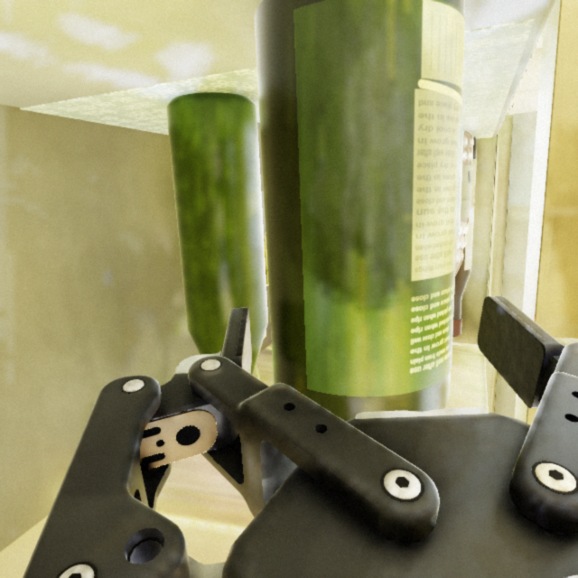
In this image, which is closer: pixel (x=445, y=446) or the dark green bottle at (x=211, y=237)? That's pixel (x=445, y=446).
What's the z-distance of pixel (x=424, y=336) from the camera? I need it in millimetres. I'd estimate 134 millimetres.
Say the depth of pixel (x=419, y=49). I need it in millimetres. About 115 millimetres from the camera.
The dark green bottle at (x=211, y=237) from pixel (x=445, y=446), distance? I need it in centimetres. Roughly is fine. Roughly 21 centimetres.
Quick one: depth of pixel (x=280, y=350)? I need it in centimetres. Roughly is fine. It's about 15 centimetres away.
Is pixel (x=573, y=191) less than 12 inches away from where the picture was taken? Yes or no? Yes
